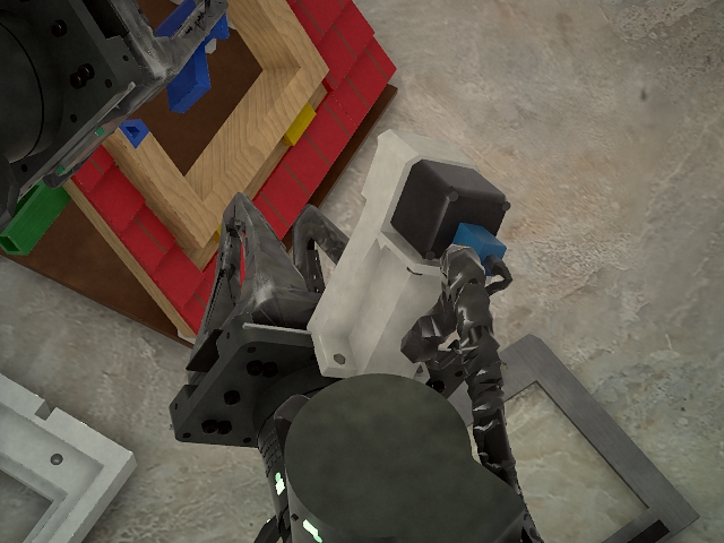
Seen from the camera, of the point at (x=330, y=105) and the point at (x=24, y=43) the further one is the point at (x=330, y=105).
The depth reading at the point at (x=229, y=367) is twenty-two inches.
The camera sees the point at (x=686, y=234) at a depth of thirty-eight inches.
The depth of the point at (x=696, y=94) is forty inches.
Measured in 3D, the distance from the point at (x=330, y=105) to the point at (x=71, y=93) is fifteen inches.
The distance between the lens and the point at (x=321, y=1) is thirty-seven inches.
